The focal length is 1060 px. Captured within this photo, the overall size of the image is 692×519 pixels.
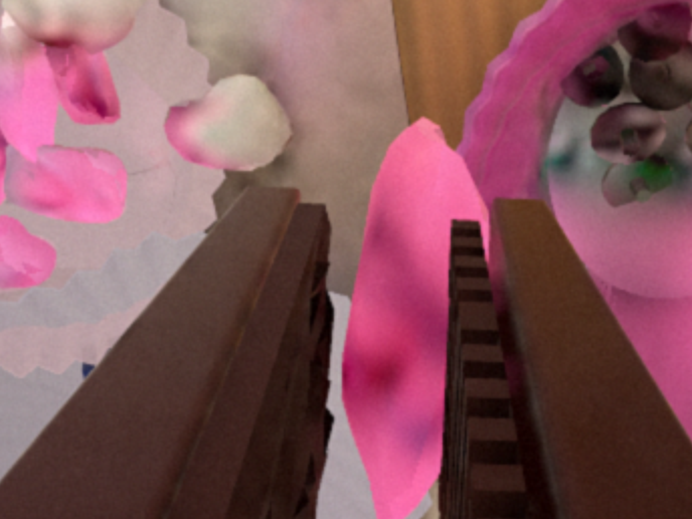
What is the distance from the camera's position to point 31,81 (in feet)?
0.538

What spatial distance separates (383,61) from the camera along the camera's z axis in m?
0.173

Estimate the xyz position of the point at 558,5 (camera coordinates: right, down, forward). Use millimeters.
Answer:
(28, -34, 139)

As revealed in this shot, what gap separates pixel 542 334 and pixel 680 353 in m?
0.130

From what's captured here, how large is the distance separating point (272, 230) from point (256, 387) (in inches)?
0.83

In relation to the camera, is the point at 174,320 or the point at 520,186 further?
the point at 520,186

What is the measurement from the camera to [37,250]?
0.578 feet

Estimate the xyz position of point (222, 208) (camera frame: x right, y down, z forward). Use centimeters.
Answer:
(-2.1, -0.9, 18.5)

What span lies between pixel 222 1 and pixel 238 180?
1.17 inches

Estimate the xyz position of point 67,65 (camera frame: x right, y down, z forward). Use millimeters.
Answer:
(-42, -30, 165)

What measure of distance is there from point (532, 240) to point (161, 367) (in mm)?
28

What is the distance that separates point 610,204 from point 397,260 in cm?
10.9

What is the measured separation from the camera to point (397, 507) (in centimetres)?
7.3

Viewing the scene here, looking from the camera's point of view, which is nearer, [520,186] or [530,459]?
[530,459]

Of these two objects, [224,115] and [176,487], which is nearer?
[176,487]

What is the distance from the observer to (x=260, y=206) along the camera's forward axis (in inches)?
2.83

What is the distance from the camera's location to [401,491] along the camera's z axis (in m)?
0.073

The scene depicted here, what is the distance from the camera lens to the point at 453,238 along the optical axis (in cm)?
7.0

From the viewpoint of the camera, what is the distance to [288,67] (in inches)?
6.91

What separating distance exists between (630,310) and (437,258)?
0.368 feet

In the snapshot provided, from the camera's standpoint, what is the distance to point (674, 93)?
0.530 feet
